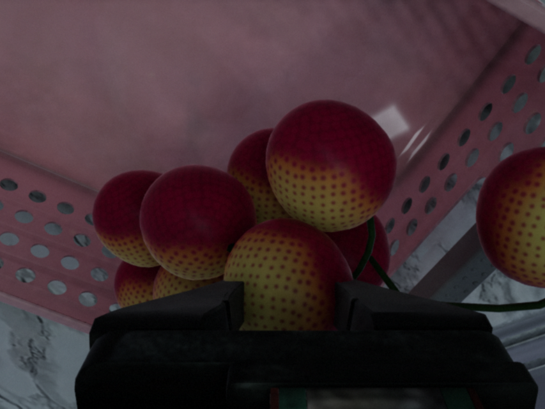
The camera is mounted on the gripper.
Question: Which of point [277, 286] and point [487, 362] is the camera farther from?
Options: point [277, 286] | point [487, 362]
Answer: point [277, 286]

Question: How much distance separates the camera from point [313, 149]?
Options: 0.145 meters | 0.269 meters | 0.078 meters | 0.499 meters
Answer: 0.145 meters

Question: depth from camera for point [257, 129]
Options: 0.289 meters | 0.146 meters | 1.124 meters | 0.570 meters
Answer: 0.289 meters

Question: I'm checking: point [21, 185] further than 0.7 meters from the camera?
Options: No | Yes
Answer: No

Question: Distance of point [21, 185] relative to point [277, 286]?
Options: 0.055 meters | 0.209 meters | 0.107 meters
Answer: 0.209 meters

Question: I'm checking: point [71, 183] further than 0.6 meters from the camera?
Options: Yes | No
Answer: No

